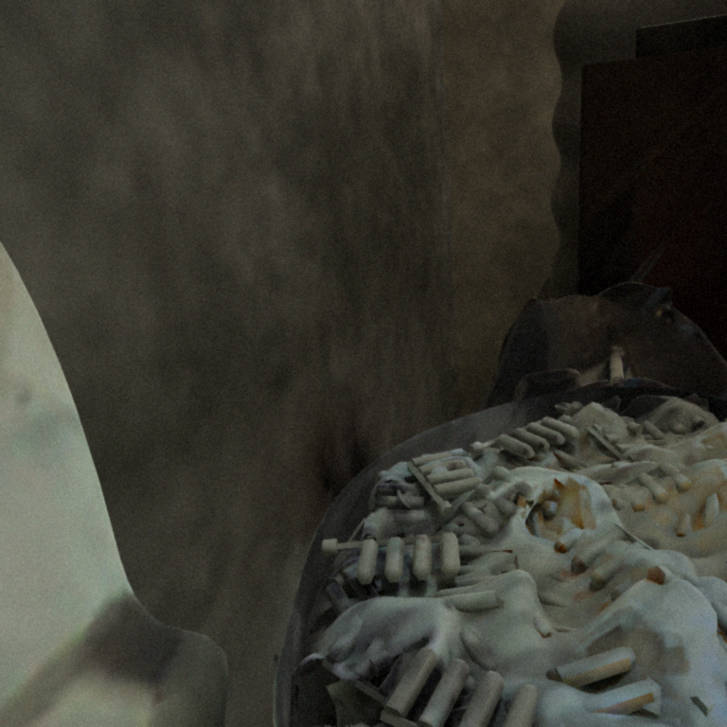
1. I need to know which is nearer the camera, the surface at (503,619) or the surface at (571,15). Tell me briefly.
Should be the surface at (503,619).
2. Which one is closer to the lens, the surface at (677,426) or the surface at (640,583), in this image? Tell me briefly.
The surface at (640,583) is nearer.
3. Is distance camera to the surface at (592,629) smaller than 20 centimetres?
nope
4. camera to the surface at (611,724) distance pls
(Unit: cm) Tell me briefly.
It's about 20.4 centimetres away.
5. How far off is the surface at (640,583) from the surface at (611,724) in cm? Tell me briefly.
I get 6.0 centimetres.
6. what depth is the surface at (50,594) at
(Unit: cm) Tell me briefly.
About 24.2 centimetres.
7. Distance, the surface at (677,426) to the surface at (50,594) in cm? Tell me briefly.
Around 37.7 centimetres, point to point.
